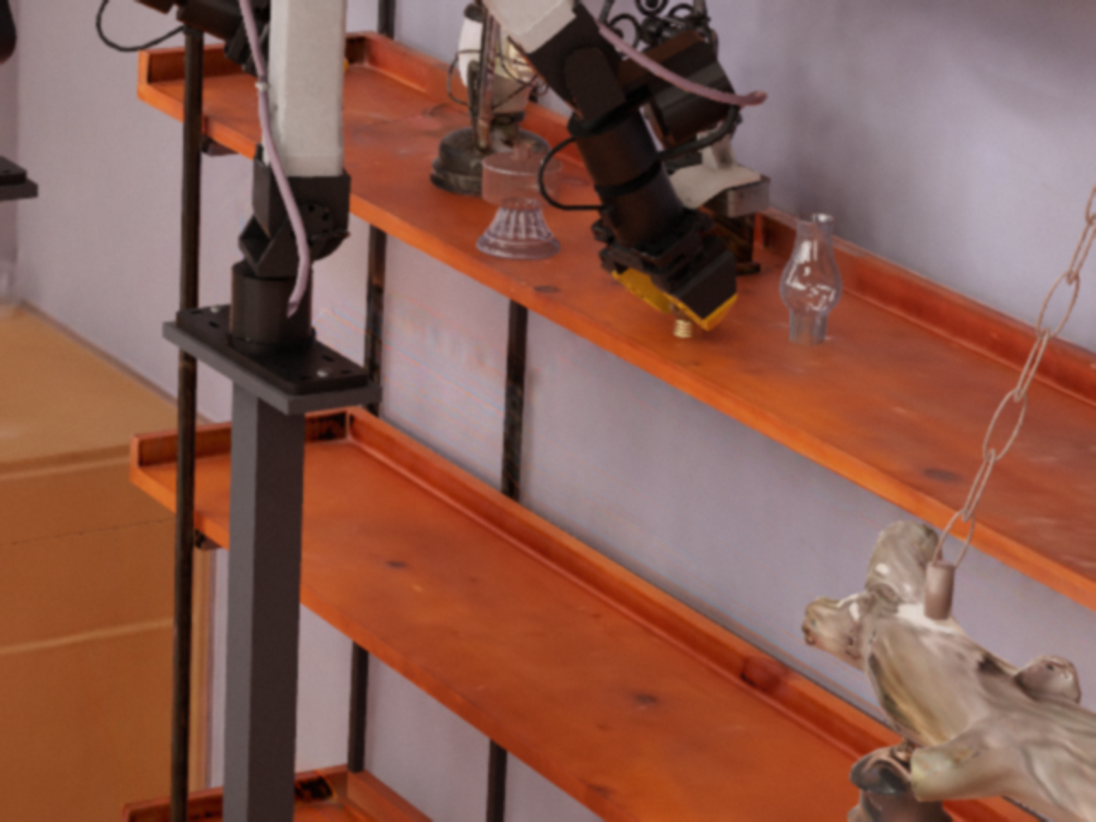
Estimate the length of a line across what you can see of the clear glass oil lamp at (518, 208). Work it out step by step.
Actual size ≈ 9.8 cm
Edges: (518, 143), (518, 259)
Apparent size = 259 - 143 = 116 px
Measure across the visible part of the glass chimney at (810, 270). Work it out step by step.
Actual size ≈ 10.6 cm
Edges: (810, 212), (810, 345)
Apparent size = 345 - 212 = 133 px
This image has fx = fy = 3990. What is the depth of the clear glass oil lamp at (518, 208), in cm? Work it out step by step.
Depth = focal length * actual size / apparent size = 3990 * 9.8 / 116 = 337.1 cm
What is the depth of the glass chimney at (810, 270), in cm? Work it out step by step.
Depth = focal length * actual size / apparent size = 3990 * 10.6 / 133 = 318.0 cm
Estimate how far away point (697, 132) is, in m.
3.081
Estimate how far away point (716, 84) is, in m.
3.059
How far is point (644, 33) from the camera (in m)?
3.345
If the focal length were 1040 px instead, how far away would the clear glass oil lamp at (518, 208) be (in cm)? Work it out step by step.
Depth = focal length * actual size / apparent size = 1040 * 9.8 / 116 = 87.9 cm
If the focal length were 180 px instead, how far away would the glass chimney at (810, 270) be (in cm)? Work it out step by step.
Depth = focal length * actual size / apparent size = 180 * 10.6 / 133 = 14.3 cm
